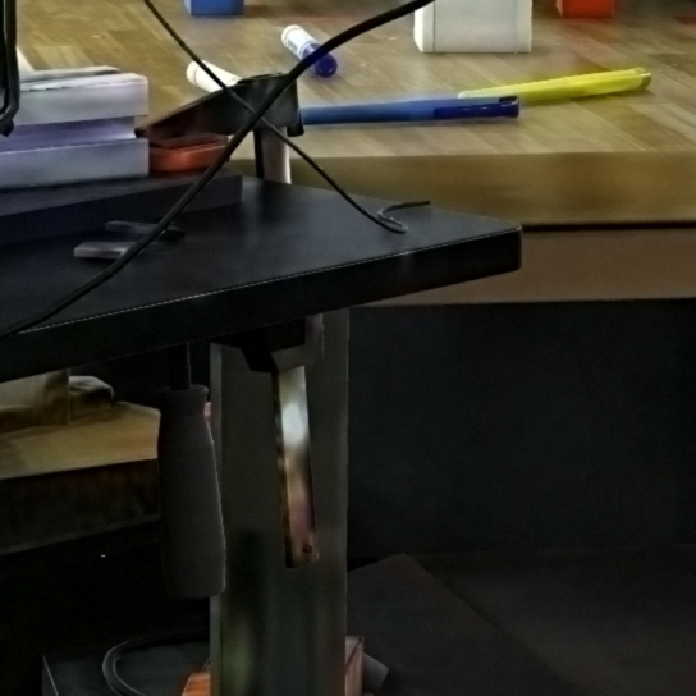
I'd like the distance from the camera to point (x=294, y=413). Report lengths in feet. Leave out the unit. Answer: 5.8
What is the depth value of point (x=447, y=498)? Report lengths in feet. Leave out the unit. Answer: 11.6
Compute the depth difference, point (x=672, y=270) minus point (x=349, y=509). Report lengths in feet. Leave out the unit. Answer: -5.3
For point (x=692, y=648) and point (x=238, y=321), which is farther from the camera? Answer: point (x=692, y=648)
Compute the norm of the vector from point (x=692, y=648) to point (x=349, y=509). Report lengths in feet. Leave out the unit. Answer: 1.7
